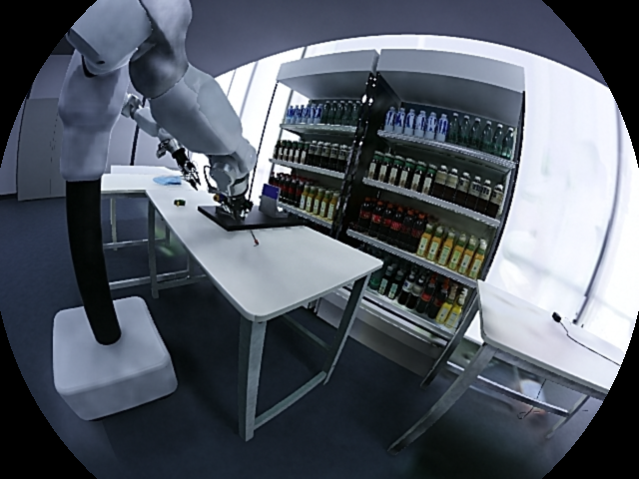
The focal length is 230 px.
Operator: What is the distance between the camera and the plate at column 263, row 222, in cm?
Robot: Approximately 86.2 centimeters
Operator: What is the distance between the camera and the point at column 396, row 403, in cm?
Robot: Approximately 92.3 centimeters
Operator: Depth comparison between the table at column 524, row 323 and the bracket at column 270, row 191: which is farther?
Robot: The bracket
Operator: does the camera sit more than 50 centimeters from the point at column 272, row 200
Reply YES or NO.
Robot: YES
Operator: Has the point at column 384, row 56 got more than 56 centimeters of space between it and the camera? Reply YES or NO.
Robot: YES
Operator: I wonder if the point at column 384, row 473 is further away from the camera than the point at column 310, row 319. Reply YES or NO.
Robot: NO
